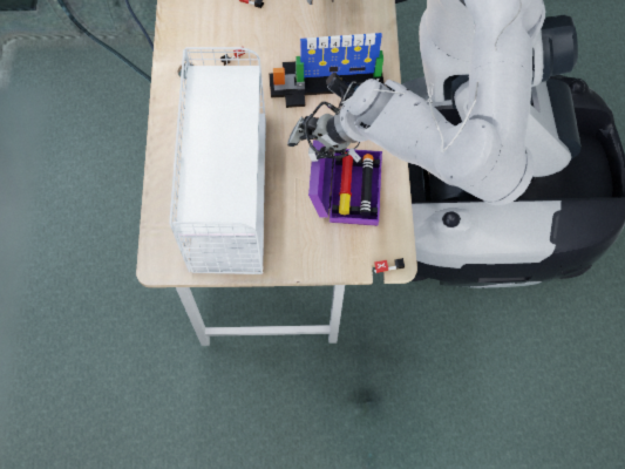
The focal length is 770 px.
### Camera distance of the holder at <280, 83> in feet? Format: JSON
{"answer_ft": 6.0}

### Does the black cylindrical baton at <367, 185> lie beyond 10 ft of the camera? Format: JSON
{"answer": false}

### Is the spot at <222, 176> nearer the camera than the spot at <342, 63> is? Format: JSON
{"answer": true}

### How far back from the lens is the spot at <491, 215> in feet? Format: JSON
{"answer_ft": 6.8}

